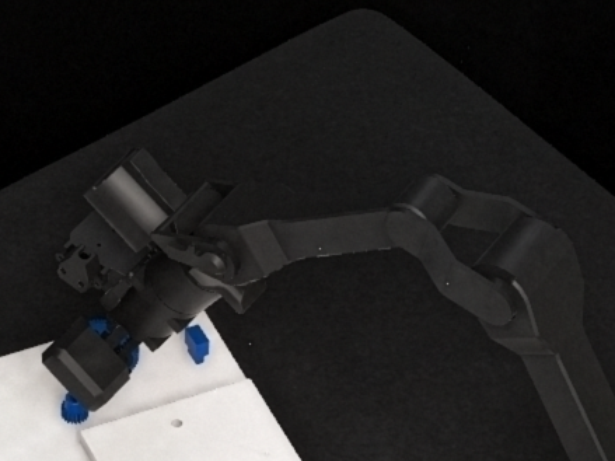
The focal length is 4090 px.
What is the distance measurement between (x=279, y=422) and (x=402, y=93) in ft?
1.353

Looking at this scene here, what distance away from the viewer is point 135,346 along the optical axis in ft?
10.534

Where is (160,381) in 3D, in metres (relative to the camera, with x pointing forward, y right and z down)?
(3.321, -0.120, 0.123)

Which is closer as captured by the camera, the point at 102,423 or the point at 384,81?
the point at 102,423

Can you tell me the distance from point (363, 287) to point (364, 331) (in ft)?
0.166

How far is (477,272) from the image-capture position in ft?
9.608

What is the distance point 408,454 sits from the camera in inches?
129.28

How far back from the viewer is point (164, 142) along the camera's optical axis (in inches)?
139.14

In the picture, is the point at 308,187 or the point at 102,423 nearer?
the point at 102,423

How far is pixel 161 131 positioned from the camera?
11.627ft

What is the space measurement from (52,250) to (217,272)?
392 mm

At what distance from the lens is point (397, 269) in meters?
3.434

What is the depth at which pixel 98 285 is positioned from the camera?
3.181m

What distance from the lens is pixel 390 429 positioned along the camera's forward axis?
3303 mm

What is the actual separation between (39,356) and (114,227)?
0.235 m

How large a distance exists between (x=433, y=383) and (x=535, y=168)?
27.5cm

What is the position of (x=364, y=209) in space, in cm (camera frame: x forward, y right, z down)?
(297.6, 4.2, -1.5)

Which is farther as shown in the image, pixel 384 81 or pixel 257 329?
pixel 384 81

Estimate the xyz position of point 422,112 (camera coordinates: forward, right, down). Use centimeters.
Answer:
(357.4, 10.0, -10.3)

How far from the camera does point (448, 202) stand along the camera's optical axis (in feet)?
9.715

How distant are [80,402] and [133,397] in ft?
0.434
